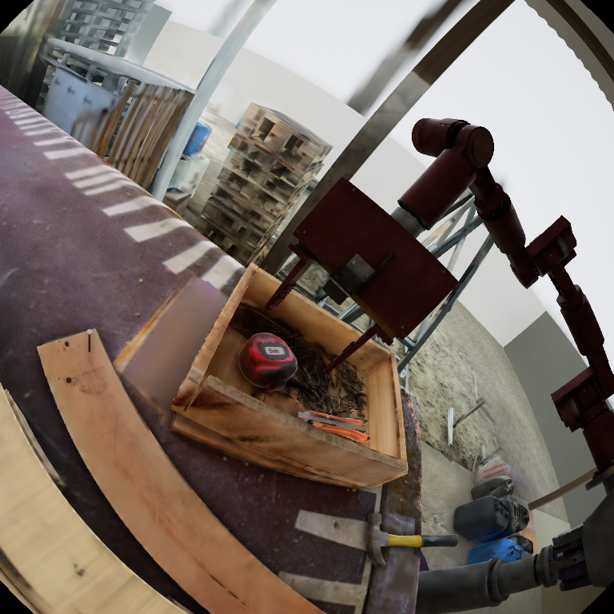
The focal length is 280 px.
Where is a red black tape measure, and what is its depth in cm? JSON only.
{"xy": [268, 360], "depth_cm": 35.9}
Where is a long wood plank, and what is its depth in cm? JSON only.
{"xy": [239, 582], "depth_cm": 18.8}
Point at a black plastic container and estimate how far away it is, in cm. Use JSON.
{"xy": [491, 510], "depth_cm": 121.6}
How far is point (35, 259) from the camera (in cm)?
28.6
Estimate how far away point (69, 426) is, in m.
0.198
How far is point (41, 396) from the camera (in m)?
0.205
